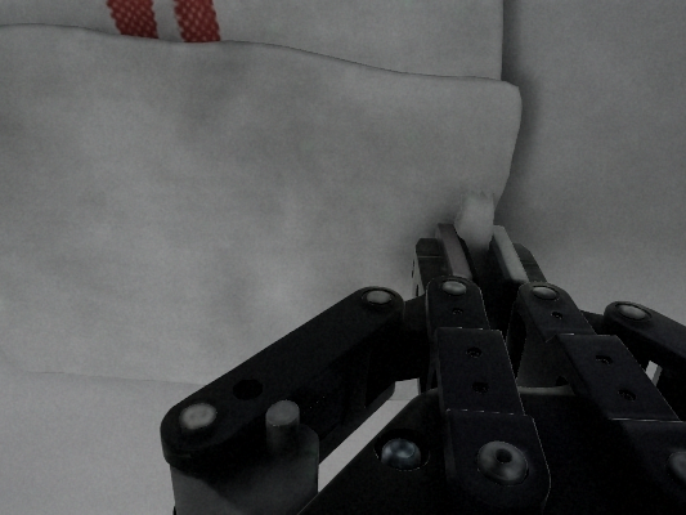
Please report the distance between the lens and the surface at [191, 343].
Around 0.204 metres.
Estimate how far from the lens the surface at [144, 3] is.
Approximately 0.126 metres.
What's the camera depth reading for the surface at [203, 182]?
About 0.156 metres.
